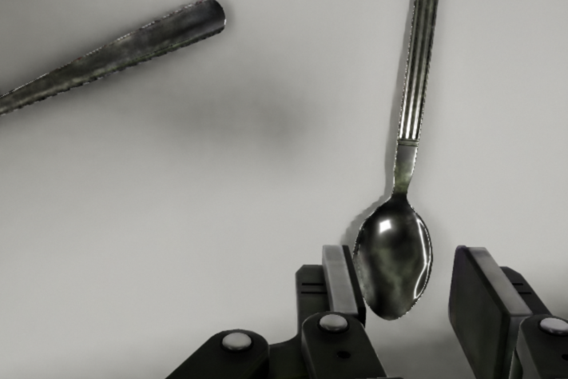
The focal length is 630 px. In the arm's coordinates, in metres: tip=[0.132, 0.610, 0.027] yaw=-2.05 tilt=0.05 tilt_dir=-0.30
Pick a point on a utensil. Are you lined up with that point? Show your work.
Utensil: pixel (212, 21)
Spot straight below the gripper: (362, 191)
Gap right in the picture ≈ -0.057 m
Gap up in the picture ≈ 0.063 m
Picture right, in the arm's axes = (cos(yaw), sin(yaw)) = (cos(-2.05), sin(-2.05)) = (-0.461, -0.887)
Picture up, in the arm's axes = (-sin(yaw), cos(yaw)) = (0.887, -0.461)
Move = gap right · picture right + gap up · picture up = -0.057 · (-0.461, -0.887) + 0.063 · (0.887, -0.461) = (0.082, 0.022) m
New position = tip + move = (0.132, 0.610) + (0.082, 0.022) = (0.214, 0.632) m
Length of the move = √(0.082² + 0.022²) = 0.085 m
Lined up (within 0.02 m)? 0.085 ≥ 0.02, so no
